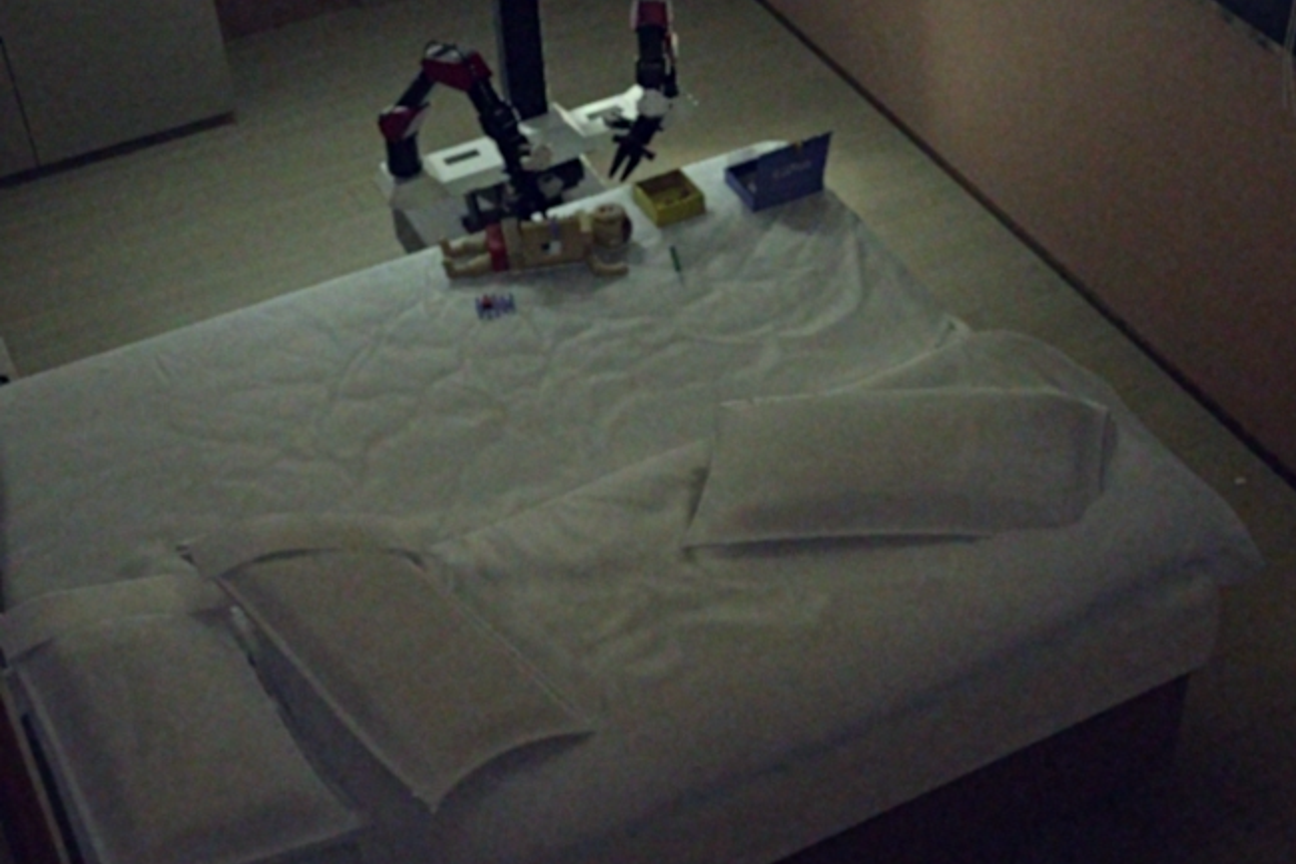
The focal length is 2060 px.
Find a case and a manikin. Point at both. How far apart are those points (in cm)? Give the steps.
Case: pixel (797, 180), depth: about 482.2 cm
Manikin: pixel (536, 244), depth: about 453.1 cm
Difference across the image: about 60.6 cm
Depth difference = 482.2 - 453.1 = 29.1 cm
Straight-line distance = sqrt(difference across the image^2 + depth difference^2) = sqrt(60.6^2 + 29.1^2) = 67.2 cm
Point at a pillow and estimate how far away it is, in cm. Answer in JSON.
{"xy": [398, 697], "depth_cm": 339.1}
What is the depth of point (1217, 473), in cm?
498.9
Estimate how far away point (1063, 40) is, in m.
5.20
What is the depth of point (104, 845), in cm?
317.6
